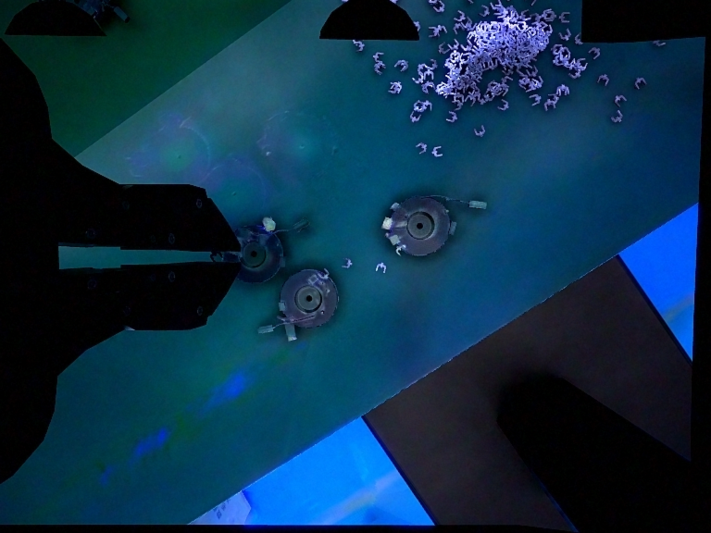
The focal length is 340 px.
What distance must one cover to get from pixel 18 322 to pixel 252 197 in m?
0.193

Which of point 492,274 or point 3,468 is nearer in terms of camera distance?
point 3,468

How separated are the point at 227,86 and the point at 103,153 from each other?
0.105m

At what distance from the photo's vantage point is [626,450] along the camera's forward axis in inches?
16.69

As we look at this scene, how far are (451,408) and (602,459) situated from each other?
24.8 centimetres

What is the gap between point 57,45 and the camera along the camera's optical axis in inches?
9.84

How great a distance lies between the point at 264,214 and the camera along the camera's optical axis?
245mm

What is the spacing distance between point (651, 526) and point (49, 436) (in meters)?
0.555

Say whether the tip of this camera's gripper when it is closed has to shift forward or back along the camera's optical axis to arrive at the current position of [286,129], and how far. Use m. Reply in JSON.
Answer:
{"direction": "forward", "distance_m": 0.040}

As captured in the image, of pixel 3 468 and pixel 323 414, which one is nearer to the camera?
pixel 3 468

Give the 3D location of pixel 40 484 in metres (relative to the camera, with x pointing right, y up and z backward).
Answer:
(-0.245, -0.169, -0.261)

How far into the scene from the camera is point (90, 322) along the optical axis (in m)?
0.101

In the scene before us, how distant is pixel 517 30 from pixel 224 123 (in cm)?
21.6

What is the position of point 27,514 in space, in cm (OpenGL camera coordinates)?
(-25.6, -19.3, -26.2)

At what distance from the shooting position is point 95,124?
25.1cm

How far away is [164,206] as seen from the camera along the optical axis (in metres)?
0.130

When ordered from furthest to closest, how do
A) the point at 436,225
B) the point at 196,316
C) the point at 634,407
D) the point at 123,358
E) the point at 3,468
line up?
the point at 634,407 > the point at 123,358 > the point at 436,225 > the point at 196,316 > the point at 3,468

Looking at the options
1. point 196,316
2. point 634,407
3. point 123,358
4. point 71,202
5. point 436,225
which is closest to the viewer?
point 71,202

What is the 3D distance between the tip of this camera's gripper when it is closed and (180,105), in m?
0.128

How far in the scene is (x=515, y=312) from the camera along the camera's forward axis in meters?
0.239

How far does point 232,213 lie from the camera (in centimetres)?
24.6

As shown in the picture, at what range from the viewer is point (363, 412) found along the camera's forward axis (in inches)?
9.72

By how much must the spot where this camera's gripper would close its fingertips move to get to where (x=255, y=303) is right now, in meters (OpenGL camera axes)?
(0.009, -0.033, -0.045)

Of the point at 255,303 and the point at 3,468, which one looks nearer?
the point at 3,468

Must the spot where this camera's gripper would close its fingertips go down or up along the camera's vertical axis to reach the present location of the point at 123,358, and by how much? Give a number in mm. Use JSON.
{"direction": "down", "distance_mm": 76}

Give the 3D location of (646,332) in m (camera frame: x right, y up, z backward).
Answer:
(0.534, -0.121, -0.616)

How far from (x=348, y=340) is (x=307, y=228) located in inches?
3.45
